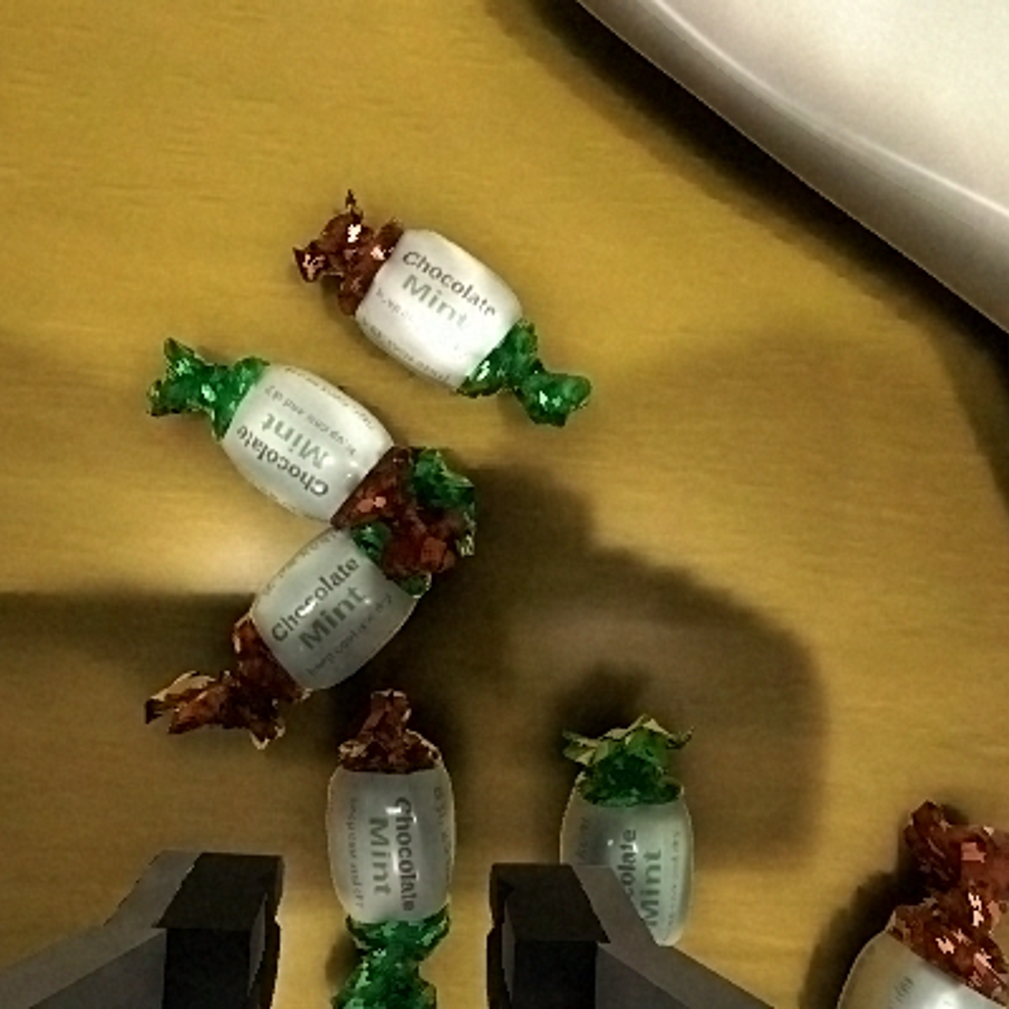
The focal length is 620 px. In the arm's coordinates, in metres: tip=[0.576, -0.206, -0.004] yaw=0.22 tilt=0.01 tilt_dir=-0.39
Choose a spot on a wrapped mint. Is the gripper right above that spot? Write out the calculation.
Wrapped mint: pixel (407, 909)
Spot straight below the gripper: (387, 871)
Gap right in the picture: about 0.003 m
Gap up in the picture: about -0.006 m
Picture right, in the arm's axes = (cos(yaw), sin(yaw)) = (cos(0.22), sin(0.22)) = (0.976, 0.218)
Picture up, in the arm's axes = (-sin(yaw), cos(yaw)) = (-0.218, 0.976)
Move = gap right * picture right + gap up * picture up = 0.003 * (0.976, 0.218) + (-0.006) * (-0.218, 0.976) = (0.004, -0.005) m
Goal = tip + move = (0.576, -0.206) + (0.004, -0.005) = (0.580, -0.211) m
Distance to move = sqrt(0.004^2 + (-0.005)^2) = 0.006 m
Lined up (within 0.02 m)? 0.006 < 0.02, so yes
